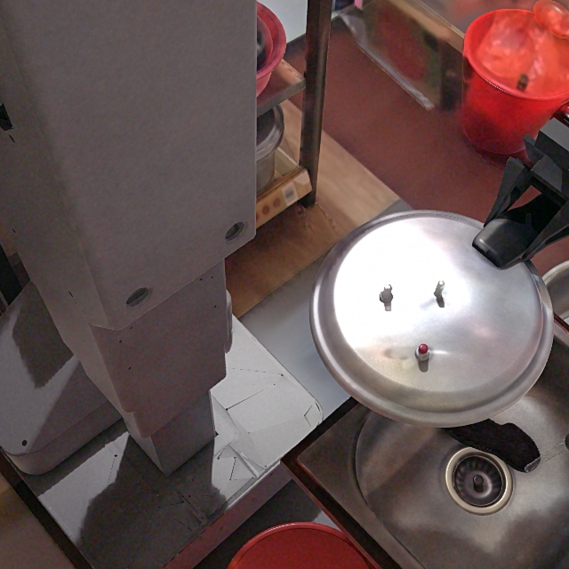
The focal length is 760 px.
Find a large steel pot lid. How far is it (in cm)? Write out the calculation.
Location: (475, 332)
Endpoints: (311, 334), (551, 303)
Size in the image = sqrt((551 - 311)**2 + (334 - 303)**2) = 242 px
Real size ~ 25.0 cm
Depth = focal length * real size / size in the image = 760 * 25.0 / 242 = 78.5 cm
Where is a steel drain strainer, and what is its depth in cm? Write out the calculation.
Location: (481, 485)
Endpoints: (459, 462), (496, 499)
Size in the image = sqrt((496 - 459)**2 + (499 - 462)**2) = 52 px
Real size ~ 7.5 cm
Depth = focal length * real size / size in the image = 760 * 7.5 / 52 = 109.6 cm
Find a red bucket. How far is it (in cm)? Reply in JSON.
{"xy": [522, 62], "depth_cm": 204.5}
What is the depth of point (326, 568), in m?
1.485
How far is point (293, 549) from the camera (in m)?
1.425
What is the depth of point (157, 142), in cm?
58.8
